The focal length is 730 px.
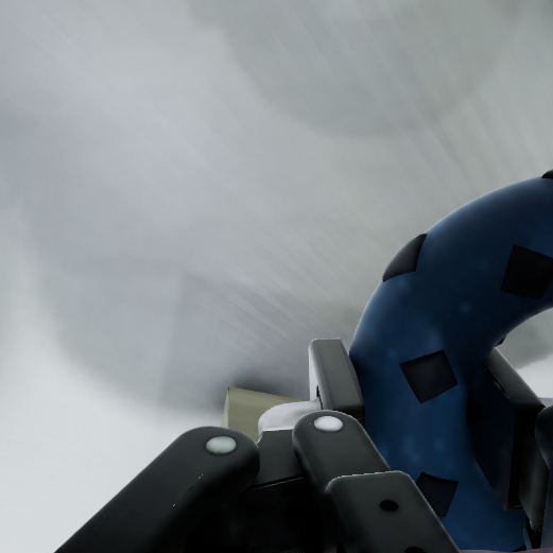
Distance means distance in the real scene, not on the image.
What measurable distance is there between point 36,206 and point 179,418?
96 mm

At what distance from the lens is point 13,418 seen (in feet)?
0.916

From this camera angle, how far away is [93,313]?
26.8cm

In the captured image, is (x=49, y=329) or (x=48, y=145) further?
(x=49, y=329)

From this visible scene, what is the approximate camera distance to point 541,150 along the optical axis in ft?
0.848

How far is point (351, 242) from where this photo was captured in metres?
0.265

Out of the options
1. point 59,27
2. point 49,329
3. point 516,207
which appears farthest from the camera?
point 49,329

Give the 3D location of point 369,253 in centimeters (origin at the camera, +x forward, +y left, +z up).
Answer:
(26.7, -3.4, 0.8)

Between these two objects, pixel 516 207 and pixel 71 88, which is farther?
pixel 71 88

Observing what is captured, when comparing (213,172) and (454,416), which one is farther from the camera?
(213,172)

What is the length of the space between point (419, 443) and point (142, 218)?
0.471ft

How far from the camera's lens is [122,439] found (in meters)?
0.284

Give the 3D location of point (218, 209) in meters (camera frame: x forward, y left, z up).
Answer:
(0.259, 0.021, 0.024)

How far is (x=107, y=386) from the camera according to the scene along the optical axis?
277 mm

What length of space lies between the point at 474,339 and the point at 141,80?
15.2 centimetres

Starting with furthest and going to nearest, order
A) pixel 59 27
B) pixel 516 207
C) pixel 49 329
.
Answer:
pixel 49 329 > pixel 59 27 > pixel 516 207

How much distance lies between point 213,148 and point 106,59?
4.6 cm

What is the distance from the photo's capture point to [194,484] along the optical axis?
0.107 m

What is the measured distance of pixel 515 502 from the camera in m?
0.138

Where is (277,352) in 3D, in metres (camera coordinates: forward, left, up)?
(0.277, 0.000, -0.029)

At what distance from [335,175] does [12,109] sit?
11.2 cm

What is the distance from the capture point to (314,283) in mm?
269

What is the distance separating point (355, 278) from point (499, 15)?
0.101 m
